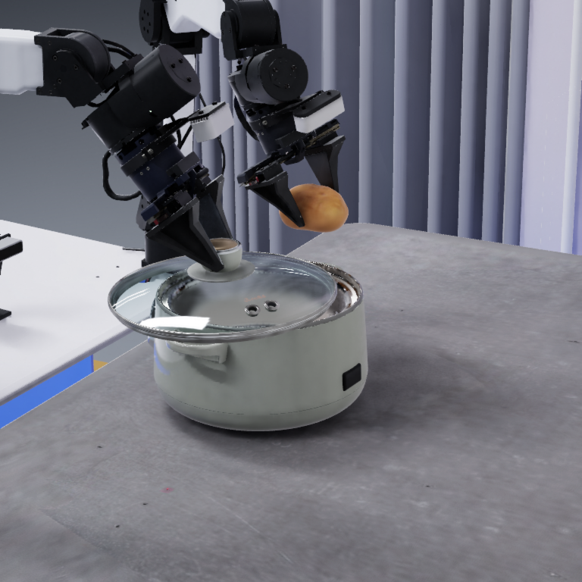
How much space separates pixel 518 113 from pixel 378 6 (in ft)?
1.184

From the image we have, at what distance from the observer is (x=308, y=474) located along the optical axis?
1604 millimetres

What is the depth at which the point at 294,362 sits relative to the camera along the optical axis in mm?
1650

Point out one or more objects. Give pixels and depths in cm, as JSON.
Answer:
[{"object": "clear glass lid", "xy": [280, 280], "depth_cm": 153.9}]

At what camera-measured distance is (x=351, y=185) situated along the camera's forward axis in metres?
3.232

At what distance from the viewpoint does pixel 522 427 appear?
1.709 metres

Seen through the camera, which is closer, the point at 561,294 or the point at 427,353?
the point at 427,353

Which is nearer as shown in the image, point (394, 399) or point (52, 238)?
point (394, 399)

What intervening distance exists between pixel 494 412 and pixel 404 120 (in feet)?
4.628

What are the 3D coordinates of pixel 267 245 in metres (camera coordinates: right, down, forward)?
(-0.051, -0.100, 3.363)

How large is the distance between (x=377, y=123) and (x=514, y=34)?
0.363m

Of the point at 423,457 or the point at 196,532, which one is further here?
the point at 423,457

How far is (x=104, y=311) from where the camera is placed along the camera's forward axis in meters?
2.053

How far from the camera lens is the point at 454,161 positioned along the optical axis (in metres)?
3.100

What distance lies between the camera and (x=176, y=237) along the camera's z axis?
1522 millimetres

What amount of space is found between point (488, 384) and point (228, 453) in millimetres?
355

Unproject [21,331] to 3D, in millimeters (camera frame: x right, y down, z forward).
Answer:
(-352, 53, 1980)

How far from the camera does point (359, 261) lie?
225.4 centimetres
